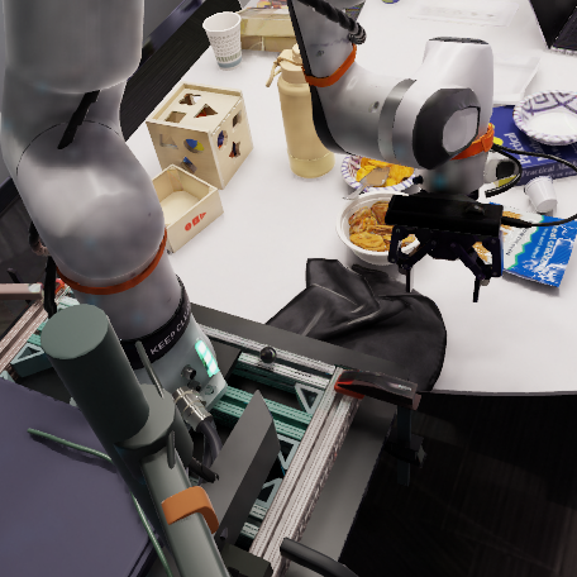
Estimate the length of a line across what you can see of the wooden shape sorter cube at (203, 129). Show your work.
True size ≈ 22.4 cm
Endpoints: (151, 112), (254, 147)
Apparent size = √((254 − 151)² + (147 − 112)²) = 109 px
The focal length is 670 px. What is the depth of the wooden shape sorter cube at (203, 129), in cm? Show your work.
Depth = focal length × true size / apparent size = 670 × 22.4 / 109 = 137.7 cm
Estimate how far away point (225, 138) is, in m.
1.293
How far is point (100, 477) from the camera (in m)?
0.607
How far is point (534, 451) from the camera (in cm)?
164.2
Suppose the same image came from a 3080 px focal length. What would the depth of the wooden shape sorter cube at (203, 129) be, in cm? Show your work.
Depth = focal length × true size / apparent size = 3080 × 22.4 / 109 = 633.0 cm
